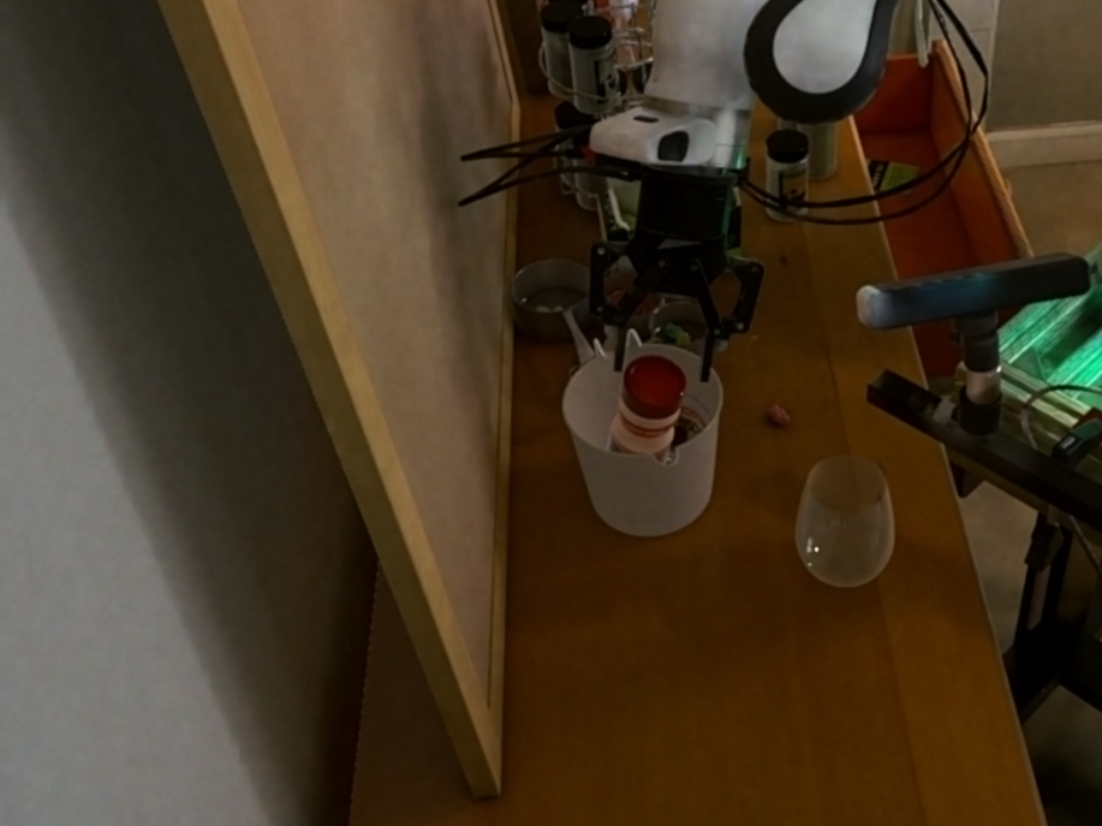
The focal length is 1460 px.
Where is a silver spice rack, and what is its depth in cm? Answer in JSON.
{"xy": [651, 16], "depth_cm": 150.5}
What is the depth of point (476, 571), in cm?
110.8
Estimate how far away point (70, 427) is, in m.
0.716
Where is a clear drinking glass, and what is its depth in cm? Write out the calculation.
Position in the image: (824, 532)
Endpoints: (844, 454), (844, 586)
Size in the image = 586 - 454 = 132 px
Real size ≈ 10.5 cm
Depth = focal length × real size / size in the image = 1460 × 10.5 / 132 = 116.1 cm
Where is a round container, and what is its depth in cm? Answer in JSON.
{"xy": [573, 279], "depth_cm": 148.5}
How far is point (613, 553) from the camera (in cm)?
123.5
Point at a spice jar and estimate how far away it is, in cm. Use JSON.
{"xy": [589, 78], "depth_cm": 144.8}
